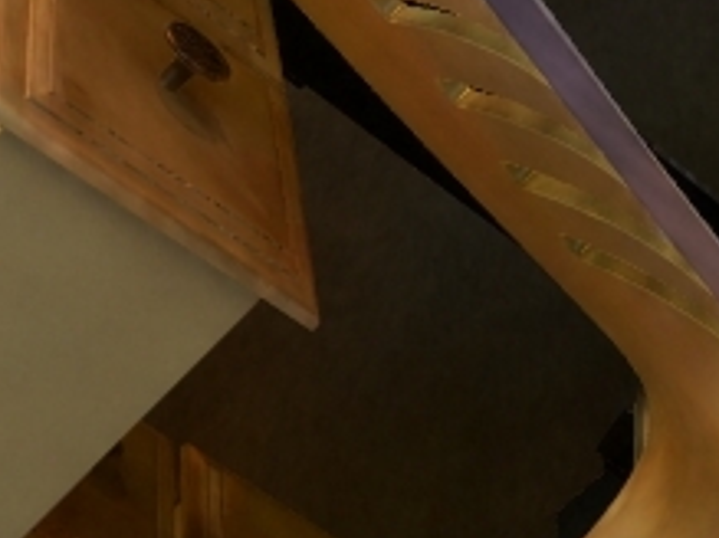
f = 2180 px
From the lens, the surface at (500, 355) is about 1.965 m away.
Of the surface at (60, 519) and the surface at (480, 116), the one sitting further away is the surface at (60, 519).
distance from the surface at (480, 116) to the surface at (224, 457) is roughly 1.537 m
